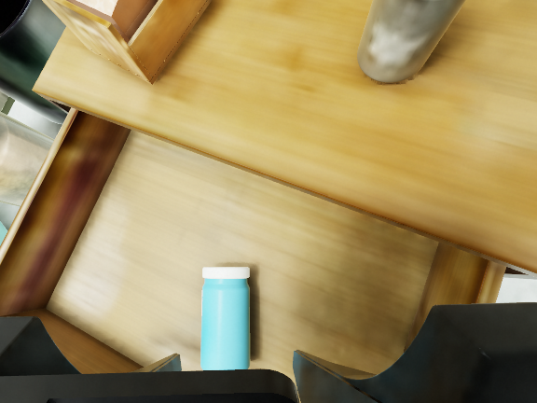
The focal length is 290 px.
The off-center distance of the wooden caddy @ (x=167, y=34) from the gripper centerline is 5 cm to the left.
Relative to the gripper's fingertips, point (x=176, y=80) is positioned 4 cm to the left, 13 cm up and 14 cm forward.
Measured against the claw, point (x=172, y=273) lies left.
The distance from the camera to the wooden caddy @ (x=167, y=34) is 22 cm.
The gripper's vertical error to the wooden caddy @ (x=167, y=34), expressed in its own frame, is 16 cm up.
